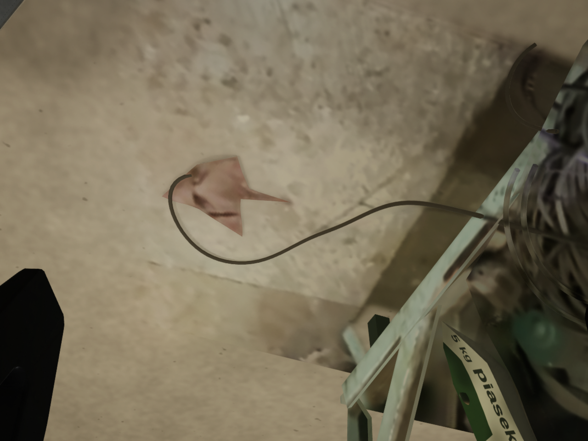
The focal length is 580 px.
Of the spot at [567, 426] and the dark cable at [455, 209], which is a longer way from the camera? Reply in plain English. When the spot at [567, 426] and the dark cable at [455, 209] are compared by camera distance, the farther is the spot at [567, 426].
Of the spot at [489, 311] and the spot at [566, 79], which is a longer way from the camera? Reply in plain English. When the spot at [489, 311] and the spot at [566, 79] are compared by camera distance, the farther is the spot at [489, 311].
Of the spot at [494, 366] and the spot at [237, 179], which is a longer way from the camera? Reply in plain English. When the spot at [494, 366] and the spot at [237, 179] are compared by camera distance, the farther is the spot at [237, 179].
Of the spot at [533, 384] and the spot at [1, 3], which is a longer way from the camera? Reply in plain English. When the spot at [533, 384] and the spot at [1, 3] are compared by camera distance, the farther is the spot at [533, 384].
Tell me the distance between the spot at [237, 179] and the dark cable at [455, 209]. [mm] Reply in plain English. The direct distance between the spot at [237, 179] and the dark cable at [455, 209] works out to 475 mm.
